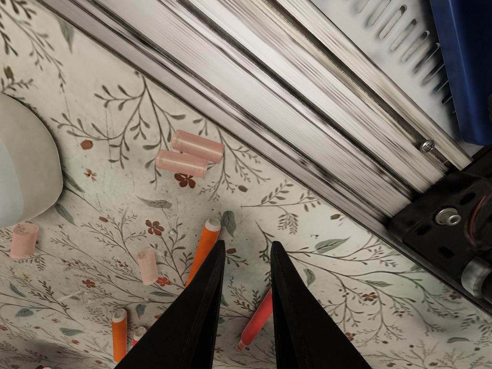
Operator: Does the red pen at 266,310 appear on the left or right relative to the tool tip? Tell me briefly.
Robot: My answer: right.
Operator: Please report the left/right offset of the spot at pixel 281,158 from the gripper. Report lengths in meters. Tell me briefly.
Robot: 0.025 m to the right, roughly.
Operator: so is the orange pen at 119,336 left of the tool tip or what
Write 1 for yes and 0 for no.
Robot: 1
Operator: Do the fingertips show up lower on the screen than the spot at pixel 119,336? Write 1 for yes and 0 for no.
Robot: 0.
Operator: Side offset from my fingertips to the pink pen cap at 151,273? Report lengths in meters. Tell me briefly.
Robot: 0.097 m to the left, approximately.
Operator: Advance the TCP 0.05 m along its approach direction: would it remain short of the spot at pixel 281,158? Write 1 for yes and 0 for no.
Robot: 1
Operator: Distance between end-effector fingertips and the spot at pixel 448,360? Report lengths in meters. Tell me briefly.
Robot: Distance is 0.376 m.
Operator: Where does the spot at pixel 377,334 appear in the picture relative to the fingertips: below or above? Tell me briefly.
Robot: The spot at pixel 377,334 appears below the fingertips in the picture.
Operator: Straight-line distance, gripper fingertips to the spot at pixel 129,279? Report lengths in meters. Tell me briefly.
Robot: I'd put it at 0.179 m.
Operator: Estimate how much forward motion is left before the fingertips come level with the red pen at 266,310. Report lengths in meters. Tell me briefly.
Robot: Roughly 0.021 m ahead of the tips.
